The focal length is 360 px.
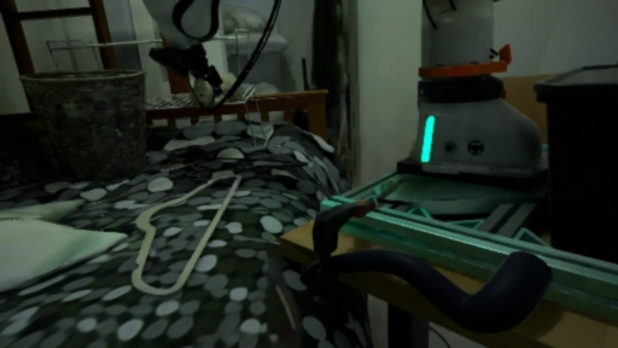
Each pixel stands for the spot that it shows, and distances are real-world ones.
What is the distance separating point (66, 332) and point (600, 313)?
494 millimetres

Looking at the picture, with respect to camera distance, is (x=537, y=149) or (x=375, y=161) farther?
(x=375, y=161)

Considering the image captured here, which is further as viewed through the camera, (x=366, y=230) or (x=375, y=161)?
(x=375, y=161)

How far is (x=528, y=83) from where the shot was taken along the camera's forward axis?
6.039ft

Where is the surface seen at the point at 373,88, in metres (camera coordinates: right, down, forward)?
(0.403, -0.531, 2.215)

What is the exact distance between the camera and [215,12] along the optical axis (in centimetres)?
76.9

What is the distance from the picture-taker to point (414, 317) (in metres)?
0.739

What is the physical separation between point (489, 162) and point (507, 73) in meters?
1.984

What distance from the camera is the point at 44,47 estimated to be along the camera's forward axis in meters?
2.169

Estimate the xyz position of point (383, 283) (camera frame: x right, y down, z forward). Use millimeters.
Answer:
(83, 123, 399)

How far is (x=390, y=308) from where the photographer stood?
758mm

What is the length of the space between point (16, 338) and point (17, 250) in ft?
0.580

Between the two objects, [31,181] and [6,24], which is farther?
[6,24]

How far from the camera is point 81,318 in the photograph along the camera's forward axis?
1.201 ft

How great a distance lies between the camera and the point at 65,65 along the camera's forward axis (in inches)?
86.57

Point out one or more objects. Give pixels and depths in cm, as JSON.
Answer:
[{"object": "white wire rack", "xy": [172, 99], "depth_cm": 123.1}, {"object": "grey wicker basket", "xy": [83, 135], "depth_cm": 86.4}, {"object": "white clothes hanger", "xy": [151, 232], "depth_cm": 54.3}, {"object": "white cloth", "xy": [28, 254], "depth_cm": 47.4}]

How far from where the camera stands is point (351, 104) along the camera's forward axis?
7.366ft

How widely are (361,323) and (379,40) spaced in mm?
1938
